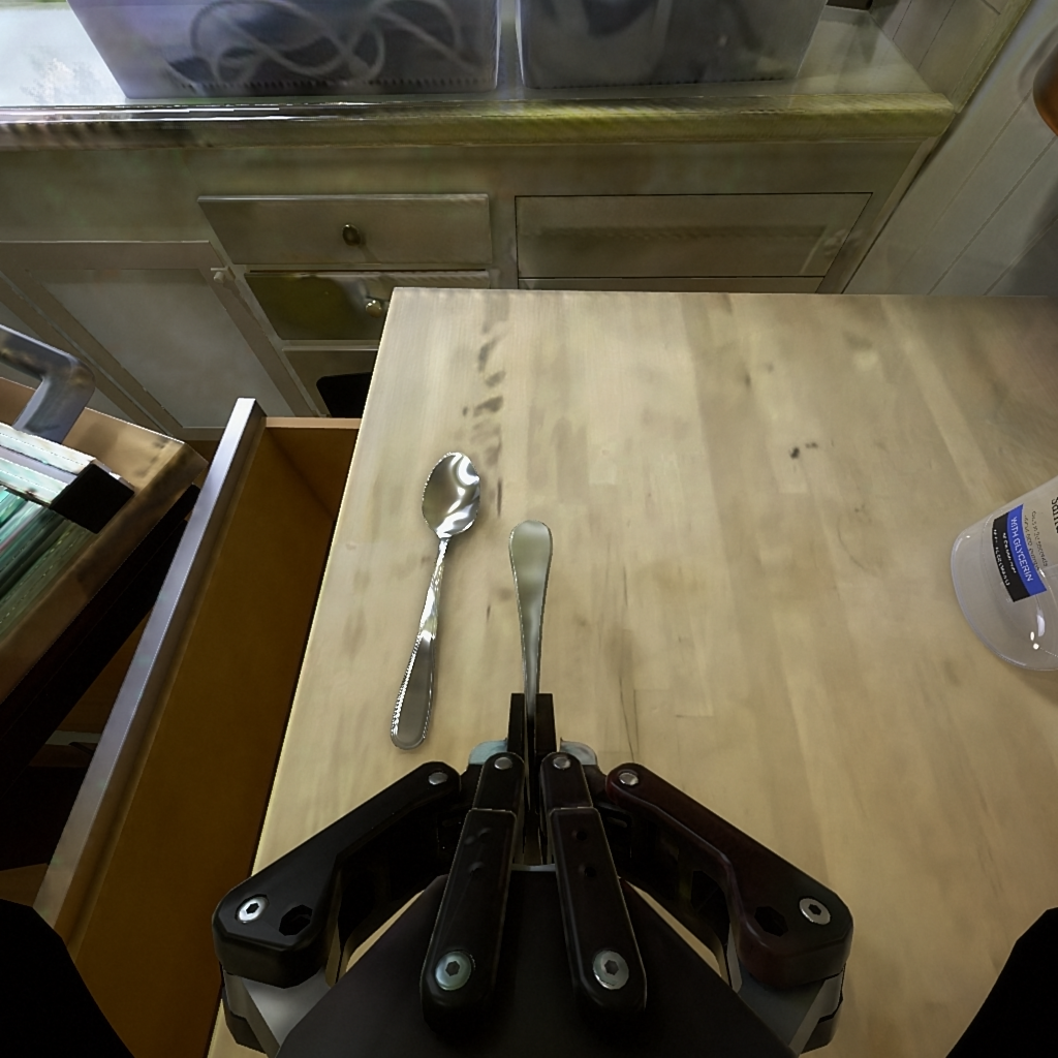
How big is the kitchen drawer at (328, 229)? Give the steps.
Real span: about 45.9 cm
Opposite edges: (213, 229), (490, 229)
Span in the image = 490 - 213 = 277 px
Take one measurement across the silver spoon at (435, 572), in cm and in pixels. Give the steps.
Real span: about 20.0 cm
Opposite edges: (401, 748), (460, 452)
Span in the image = sqrt((460 - 401)^2 + (748 - 452)^2) = 302 px
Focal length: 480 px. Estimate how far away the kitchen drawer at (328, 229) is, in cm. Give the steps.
Distance from the camera = focal length * real span / span in the image = 480 * 45.9 / 277 = 79.5 cm
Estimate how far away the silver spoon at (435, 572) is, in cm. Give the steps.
Distance from the camera = focal length * real span / span in the image = 480 * 20.0 / 302 = 31.8 cm
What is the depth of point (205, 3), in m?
0.61
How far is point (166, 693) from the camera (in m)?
0.34
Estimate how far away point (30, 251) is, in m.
0.85
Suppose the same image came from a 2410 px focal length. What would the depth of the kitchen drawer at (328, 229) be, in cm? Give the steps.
Distance from the camera = focal length * real span / span in the image = 2410 * 45.9 / 277 = 399.3 cm
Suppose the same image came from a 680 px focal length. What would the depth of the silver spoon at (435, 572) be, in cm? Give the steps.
Distance from the camera = focal length * real span / span in the image = 680 * 20.0 / 302 = 45.0 cm
